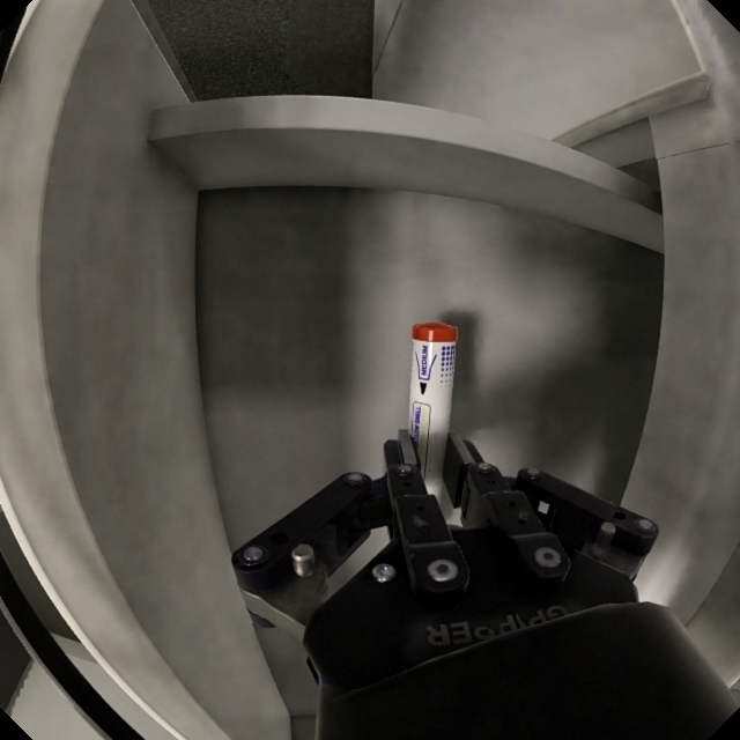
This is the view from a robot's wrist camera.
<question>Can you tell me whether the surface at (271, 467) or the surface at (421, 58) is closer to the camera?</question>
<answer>The surface at (271, 467).</answer>
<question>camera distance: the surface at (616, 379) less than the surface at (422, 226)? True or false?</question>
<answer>False.</answer>
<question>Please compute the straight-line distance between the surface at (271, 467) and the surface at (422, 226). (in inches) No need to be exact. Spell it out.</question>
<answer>Six inches.</answer>
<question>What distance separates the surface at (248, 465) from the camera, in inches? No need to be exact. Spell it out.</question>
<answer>Seven inches.</answer>
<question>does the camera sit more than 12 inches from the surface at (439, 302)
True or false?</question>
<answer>False.</answer>
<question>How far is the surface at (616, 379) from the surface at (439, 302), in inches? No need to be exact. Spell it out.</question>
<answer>Six inches.</answer>
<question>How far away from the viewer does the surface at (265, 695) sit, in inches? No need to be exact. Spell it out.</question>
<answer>Seven inches.</answer>
